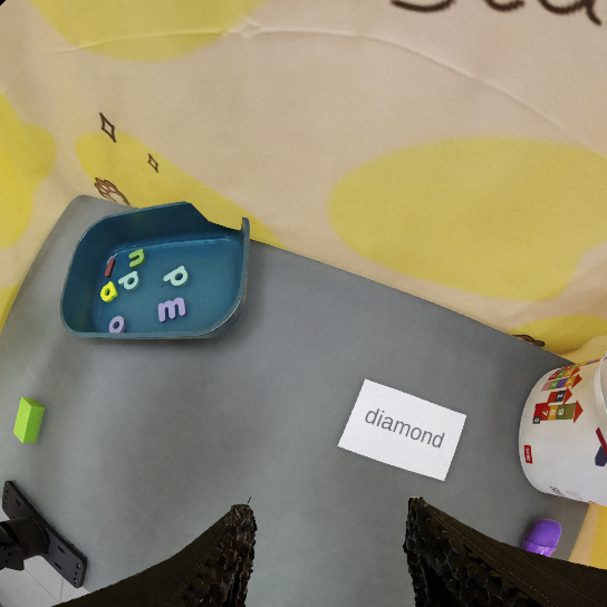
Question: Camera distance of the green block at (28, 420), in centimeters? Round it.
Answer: ~27 centimeters

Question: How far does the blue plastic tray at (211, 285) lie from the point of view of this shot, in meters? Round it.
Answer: ~0.36 meters

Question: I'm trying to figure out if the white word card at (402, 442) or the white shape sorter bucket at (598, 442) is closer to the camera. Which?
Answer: the white shape sorter bucket

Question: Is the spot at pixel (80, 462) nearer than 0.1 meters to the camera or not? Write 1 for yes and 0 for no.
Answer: 0

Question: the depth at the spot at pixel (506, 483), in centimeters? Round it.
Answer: ~26 centimeters

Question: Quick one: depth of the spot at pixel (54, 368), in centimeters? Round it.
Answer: ~33 centimeters

